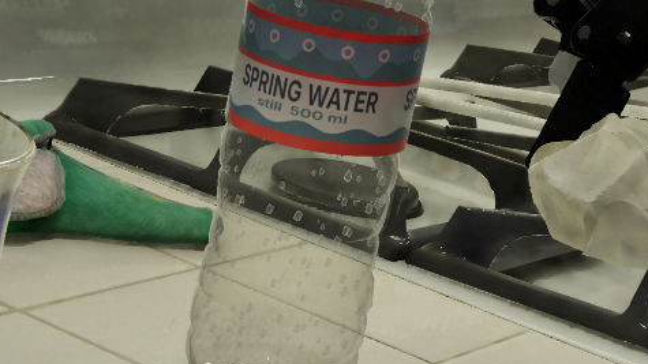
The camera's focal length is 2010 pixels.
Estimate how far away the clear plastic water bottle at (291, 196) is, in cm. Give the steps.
Real size ≈ 5.6 cm
Edge pixels: (218, 183), (385, 215)
Apparent size = sqrt((385 - 218)^2 + (215 - 183)^2) = 170 px
Depth = focal length * real size / apparent size = 2010 * 5.6 / 170 = 66.2 cm
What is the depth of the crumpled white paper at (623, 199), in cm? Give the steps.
Real size ≈ 4.6 cm
Edge pixels: (607, 114), (636, 268)
Apparent size = sqrt((636 - 607)^2 + (268 - 114)^2) = 157 px
Depth = focal length * real size / apparent size = 2010 * 4.6 / 157 = 58.9 cm
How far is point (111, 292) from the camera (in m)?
0.760
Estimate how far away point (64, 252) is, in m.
0.792
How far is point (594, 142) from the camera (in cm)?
57.9
